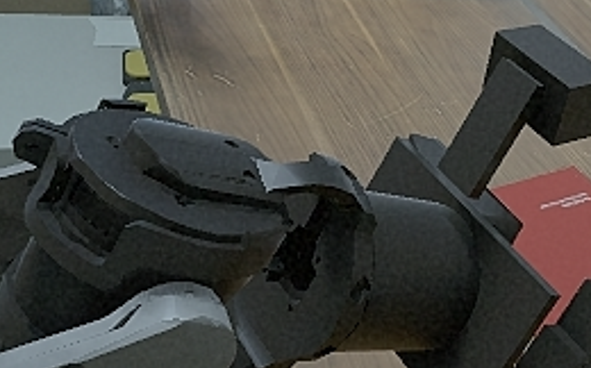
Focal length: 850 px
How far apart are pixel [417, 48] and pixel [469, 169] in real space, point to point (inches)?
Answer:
Approximately 22.9 inches
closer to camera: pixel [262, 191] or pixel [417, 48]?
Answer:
Pixel [262, 191]
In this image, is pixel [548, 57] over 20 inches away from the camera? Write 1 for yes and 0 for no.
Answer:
0
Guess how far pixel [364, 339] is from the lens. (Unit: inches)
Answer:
Approximately 11.3 inches
